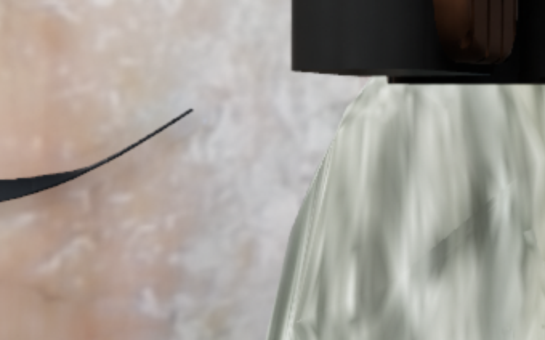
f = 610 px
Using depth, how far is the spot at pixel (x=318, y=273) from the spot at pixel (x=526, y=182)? Approx. 3.1 cm
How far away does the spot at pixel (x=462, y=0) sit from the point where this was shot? Approx. 4.3 cm
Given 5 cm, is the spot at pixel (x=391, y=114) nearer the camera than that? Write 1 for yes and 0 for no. 0
